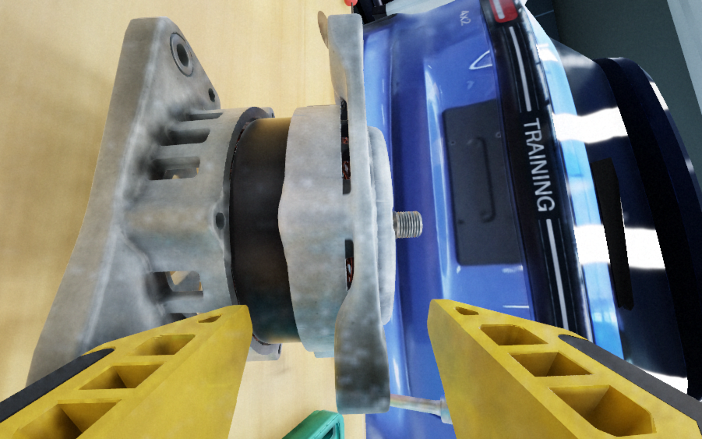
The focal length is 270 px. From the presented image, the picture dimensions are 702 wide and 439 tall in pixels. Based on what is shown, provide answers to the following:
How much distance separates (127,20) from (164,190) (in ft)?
0.43

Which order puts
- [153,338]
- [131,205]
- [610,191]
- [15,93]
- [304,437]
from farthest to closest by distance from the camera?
1. [610,191]
2. [304,437]
3. [15,93]
4. [131,205]
5. [153,338]

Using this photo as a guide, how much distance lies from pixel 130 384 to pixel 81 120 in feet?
0.44

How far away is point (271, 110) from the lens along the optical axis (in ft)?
0.54

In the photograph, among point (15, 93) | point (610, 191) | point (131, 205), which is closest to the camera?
point (131, 205)

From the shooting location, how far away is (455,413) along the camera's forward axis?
0.07 metres

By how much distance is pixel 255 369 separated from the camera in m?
0.21

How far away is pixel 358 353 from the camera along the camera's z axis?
0.230 ft

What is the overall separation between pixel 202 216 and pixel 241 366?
5.0 centimetres

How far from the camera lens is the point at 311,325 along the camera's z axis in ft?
0.35

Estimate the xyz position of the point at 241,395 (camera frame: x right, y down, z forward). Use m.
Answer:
(-0.081, 0.130, 0.192)

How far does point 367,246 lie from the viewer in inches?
3.23

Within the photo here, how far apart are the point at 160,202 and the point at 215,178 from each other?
0.02m

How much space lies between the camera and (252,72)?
0.25 meters

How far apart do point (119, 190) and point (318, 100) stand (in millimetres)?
310

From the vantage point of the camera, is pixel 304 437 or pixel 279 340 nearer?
pixel 279 340

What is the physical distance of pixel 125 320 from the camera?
82 millimetres

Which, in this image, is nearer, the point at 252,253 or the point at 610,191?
the point at 252,253

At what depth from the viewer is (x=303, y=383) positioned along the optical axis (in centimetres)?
26.2

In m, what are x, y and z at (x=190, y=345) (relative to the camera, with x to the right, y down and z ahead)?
(-0.039, 0.030, 0.063)

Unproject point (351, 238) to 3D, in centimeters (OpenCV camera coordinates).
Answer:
(0.0, 0.7, 9.0)

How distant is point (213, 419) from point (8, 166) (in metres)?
0.13
